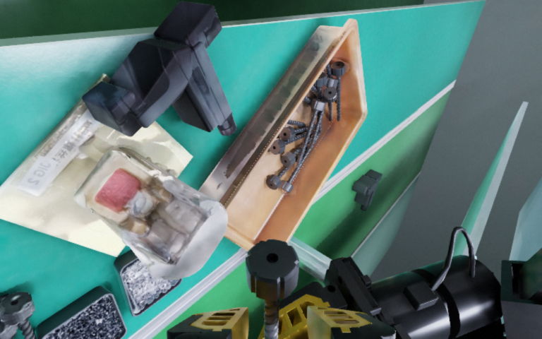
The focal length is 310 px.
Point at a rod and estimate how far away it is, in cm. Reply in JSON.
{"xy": [281, 259], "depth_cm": 14.7}
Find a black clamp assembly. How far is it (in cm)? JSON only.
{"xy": [144, 87], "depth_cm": 26.2}
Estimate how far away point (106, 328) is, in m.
0.39
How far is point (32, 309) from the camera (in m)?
0.29
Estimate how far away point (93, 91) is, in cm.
26.6
